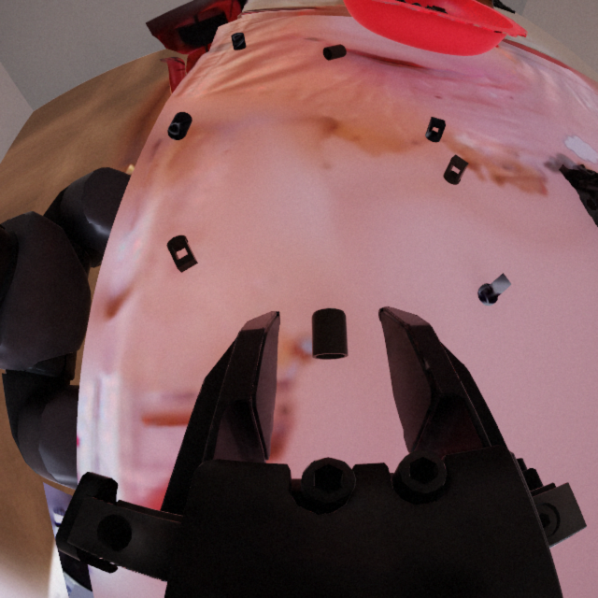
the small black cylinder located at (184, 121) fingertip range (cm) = 17.9
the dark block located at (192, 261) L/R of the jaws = left
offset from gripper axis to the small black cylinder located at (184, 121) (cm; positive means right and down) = (-9.8, -8.0)
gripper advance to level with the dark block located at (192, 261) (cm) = 4.0
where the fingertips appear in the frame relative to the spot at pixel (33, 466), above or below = above
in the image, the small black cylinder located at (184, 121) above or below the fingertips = above
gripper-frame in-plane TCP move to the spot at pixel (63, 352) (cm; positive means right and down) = (-21.4, +8.0)
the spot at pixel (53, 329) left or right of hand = left
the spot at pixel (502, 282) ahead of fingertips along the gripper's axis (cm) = 1.9
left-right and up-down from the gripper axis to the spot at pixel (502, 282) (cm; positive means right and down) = (+8.4, -0.6)
